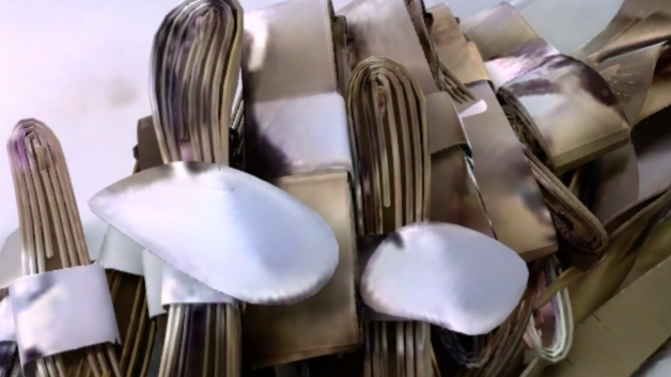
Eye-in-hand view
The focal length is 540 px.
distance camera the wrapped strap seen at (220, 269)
Looking through the camera, the wrapped strap seen at (220, 269) is about 18.0 cm away.
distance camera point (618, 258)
Looking through the camera, point (618, 258) is about 34.8 cm away.
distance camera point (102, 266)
Looking through the camera, point (102, 266) is about 22.9 cm away.
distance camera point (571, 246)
Looking through the camera, point (571, 246) is about 31.1 cm away.
